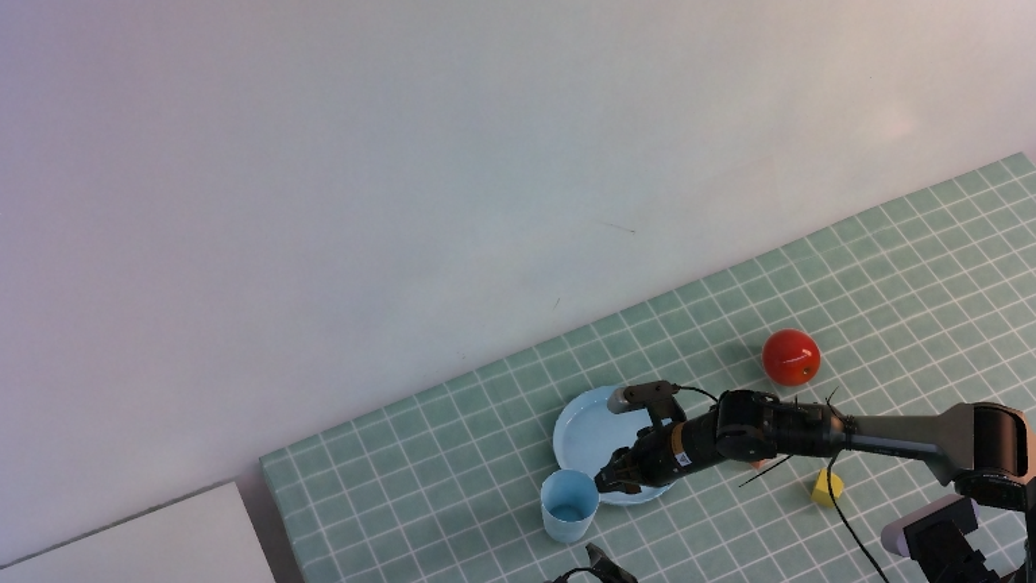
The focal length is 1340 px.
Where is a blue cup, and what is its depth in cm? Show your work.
Position in the image: (580, 501)
Edges: (569, 468), (569, 542)
Size in pixels = 542 - 468 = 74 px
Physical size ≈ 9.6 cm
Distance = focal length × physical size / size in pixels = 1340 × 9.6 / 74 = 173.8 cm
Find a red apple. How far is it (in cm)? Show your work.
Position in the image: (801, 363)
Edges: (769, 336), (811, 379)
Size in pixels = √((811 - 769)² + (379 - 336)²) = 60 px
Physical size ≈ 8.2 cm
Distance = focal length × physical size / size in pixels = 1340 × 8.2 / 60 = 183.1 cm
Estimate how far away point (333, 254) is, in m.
1.539
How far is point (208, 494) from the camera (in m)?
1.765
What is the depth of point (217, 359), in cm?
158.9
